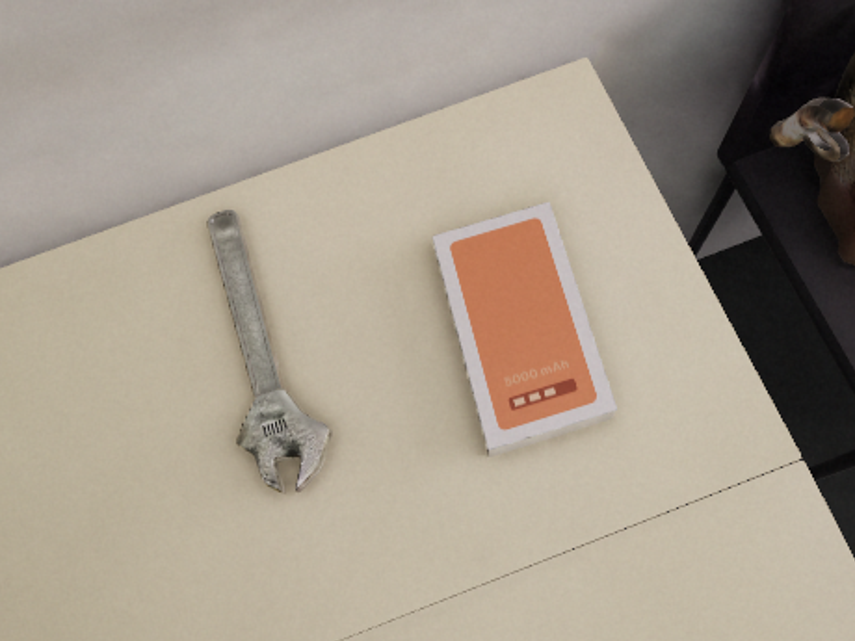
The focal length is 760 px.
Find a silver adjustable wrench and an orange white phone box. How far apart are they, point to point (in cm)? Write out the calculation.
Silver adjustable wrench: at (272, 443), depth ≈ 58.2 cm
Orange white phone box: at (551, 365), depth ≈ 57.5 cm
Difference in the image plane ≈ 22.1 cm
Depth difference = 58.2 − 57.5 = 0.7 cm
Total distance = √(difference in the image plane² + depth difference²) = √(22.1² + 0.7²) = 22.1 cm
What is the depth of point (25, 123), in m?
0.541
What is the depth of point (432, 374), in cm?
60.9
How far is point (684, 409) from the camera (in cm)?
59.1
